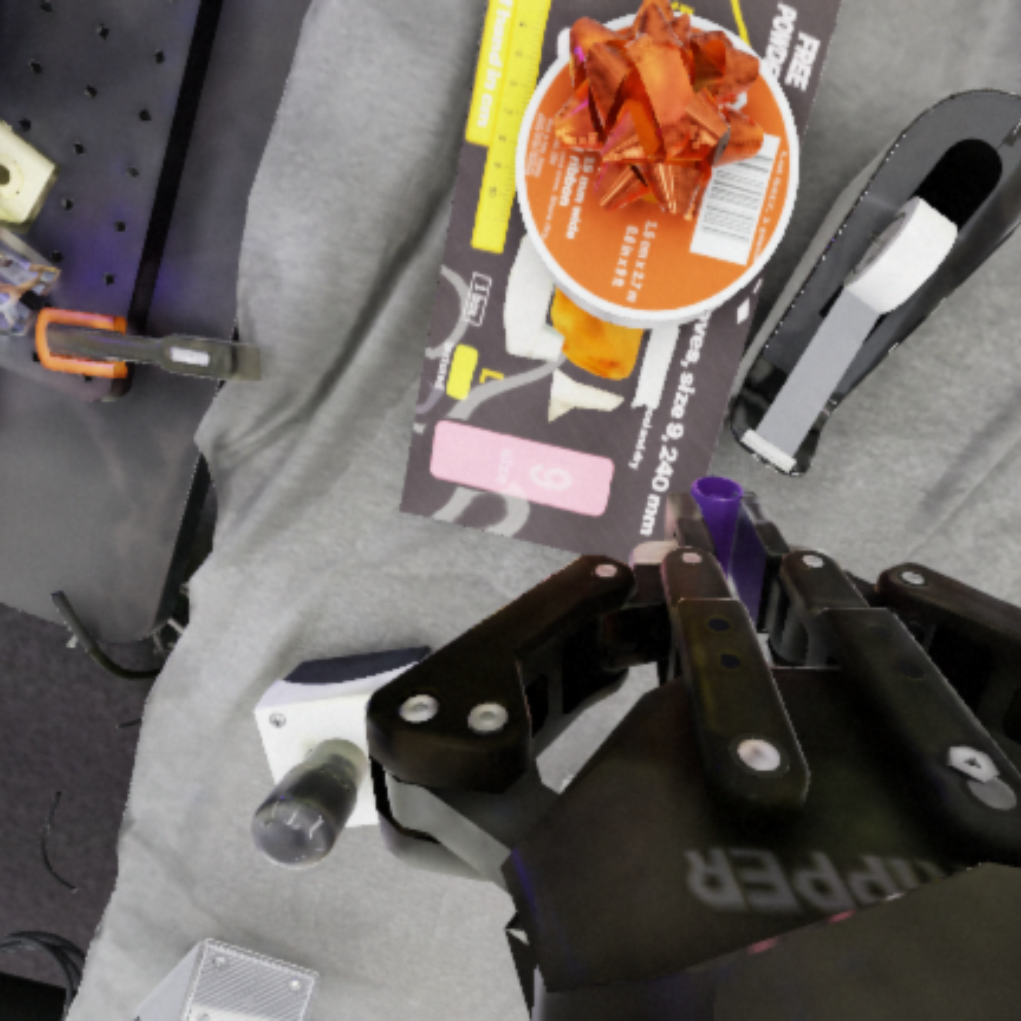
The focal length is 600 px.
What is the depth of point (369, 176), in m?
0.27
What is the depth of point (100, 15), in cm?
26.4
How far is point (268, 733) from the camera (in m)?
0.29
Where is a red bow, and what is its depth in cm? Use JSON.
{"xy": [651, 83], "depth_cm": 17.5}
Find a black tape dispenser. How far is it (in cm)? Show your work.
Position in the image: (939, 185)
Edge pixels: (824, 222), (930, 314)
Size in pixels = sqrt((930 - 824)**2 + (314 - 222)**2) = 140 px
Physical size ~ 6.4 cm
Depth = focal length * physical size / size in pixels = 600 * 6.4 / 140 = 27.4 cm
